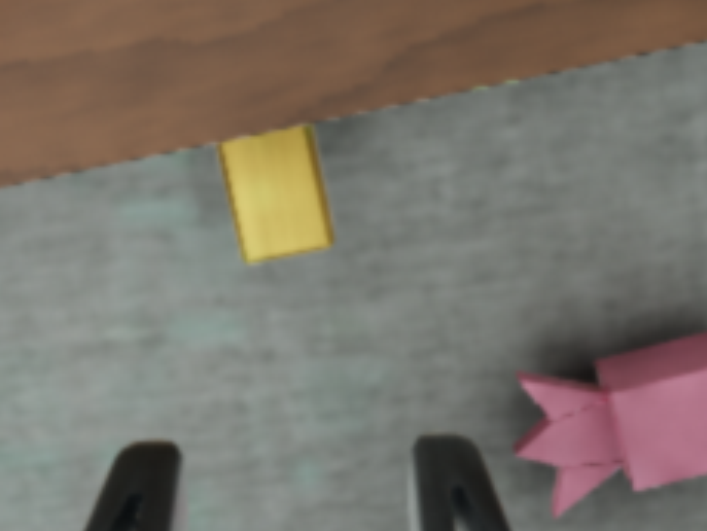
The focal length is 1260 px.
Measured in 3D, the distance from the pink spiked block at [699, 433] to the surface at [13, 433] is 94 mm.
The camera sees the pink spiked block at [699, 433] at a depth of 168 mm.
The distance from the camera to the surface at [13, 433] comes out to 179 mm.
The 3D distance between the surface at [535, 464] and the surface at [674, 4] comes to 97 mm.
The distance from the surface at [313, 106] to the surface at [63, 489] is 100 mm.
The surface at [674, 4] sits 100 mm from the camera.
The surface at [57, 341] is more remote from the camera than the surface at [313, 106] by 73 mm.
